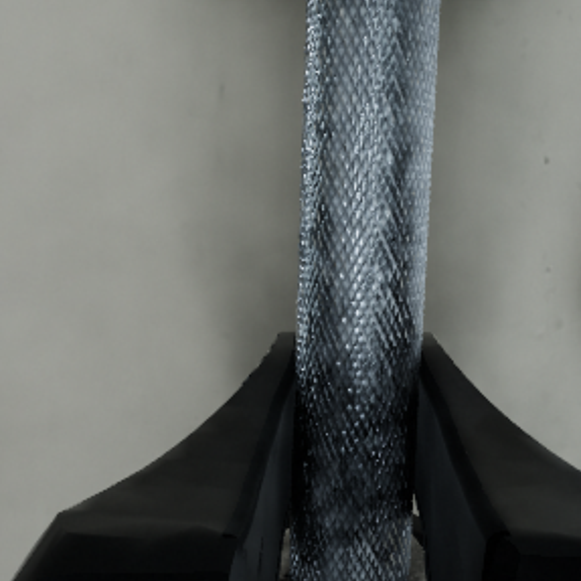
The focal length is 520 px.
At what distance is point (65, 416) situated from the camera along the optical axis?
0.165 metres

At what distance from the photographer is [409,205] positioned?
0.291 feet

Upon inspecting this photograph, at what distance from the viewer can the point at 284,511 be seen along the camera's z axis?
0.109 meters

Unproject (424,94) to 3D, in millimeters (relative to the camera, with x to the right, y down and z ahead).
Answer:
(24, -35, 85)

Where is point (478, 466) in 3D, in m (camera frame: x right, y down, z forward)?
(0.026, 0.023, 0.071)

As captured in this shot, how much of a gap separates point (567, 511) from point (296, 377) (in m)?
0.055

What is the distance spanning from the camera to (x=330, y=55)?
0.273ft

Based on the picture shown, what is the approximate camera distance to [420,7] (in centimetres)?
7.9

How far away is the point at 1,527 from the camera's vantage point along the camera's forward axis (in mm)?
174

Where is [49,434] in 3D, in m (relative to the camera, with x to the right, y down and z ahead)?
(-0.066, 0.038, 0.166)

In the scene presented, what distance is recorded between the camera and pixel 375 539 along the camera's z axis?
0.103 m

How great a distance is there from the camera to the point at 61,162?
14.6 centimetres

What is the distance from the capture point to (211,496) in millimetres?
68
